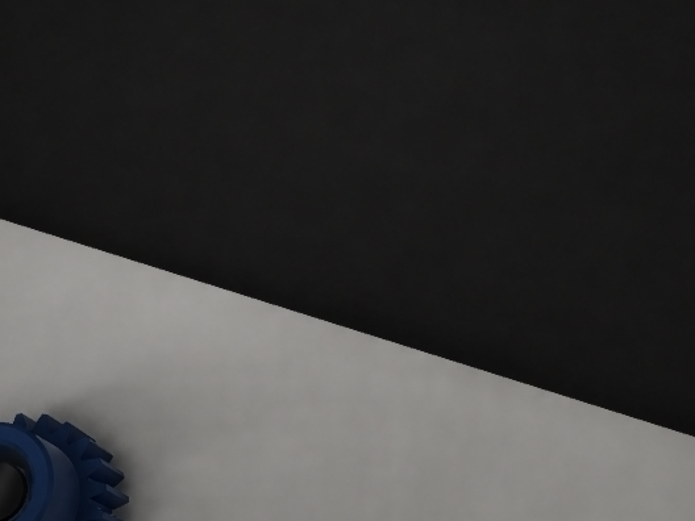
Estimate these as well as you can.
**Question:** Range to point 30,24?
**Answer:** About 191 mm.

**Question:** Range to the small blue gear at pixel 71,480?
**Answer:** About 142 mm.

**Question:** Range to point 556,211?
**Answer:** About 169 mm.

